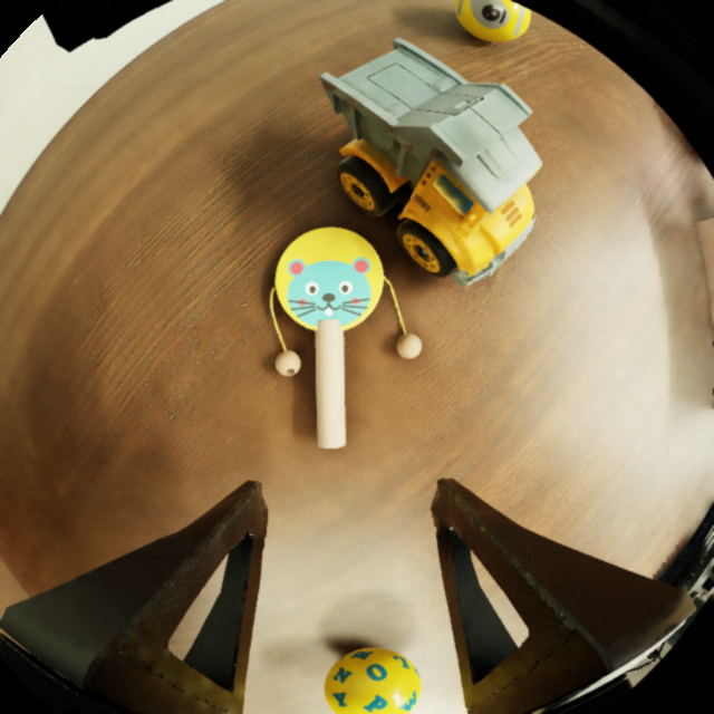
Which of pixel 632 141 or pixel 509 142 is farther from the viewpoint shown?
pixel 632 141

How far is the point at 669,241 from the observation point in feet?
0.538

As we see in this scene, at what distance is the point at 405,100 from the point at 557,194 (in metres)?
0.129

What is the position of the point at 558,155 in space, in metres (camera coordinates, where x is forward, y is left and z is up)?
(0.158, -0.137, 0.137)

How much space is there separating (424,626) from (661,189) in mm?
402

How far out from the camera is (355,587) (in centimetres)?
16.3

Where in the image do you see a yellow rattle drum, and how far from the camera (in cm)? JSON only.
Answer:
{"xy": [315, 272], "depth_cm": 14.5}

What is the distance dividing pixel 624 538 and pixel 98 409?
15.89 inches

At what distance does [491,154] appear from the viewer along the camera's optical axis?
87 millimetres

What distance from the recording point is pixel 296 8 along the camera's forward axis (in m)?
0.145

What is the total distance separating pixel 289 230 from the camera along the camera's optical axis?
0.154m

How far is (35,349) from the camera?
0.148 meters

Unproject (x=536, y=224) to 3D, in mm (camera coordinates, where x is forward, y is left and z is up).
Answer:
(159, -106, 78)

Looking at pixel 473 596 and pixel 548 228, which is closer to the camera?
pixel 473 596

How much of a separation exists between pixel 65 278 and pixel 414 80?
0.761ft

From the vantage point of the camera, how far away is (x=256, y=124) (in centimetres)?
15.0

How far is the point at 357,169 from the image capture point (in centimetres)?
12.1
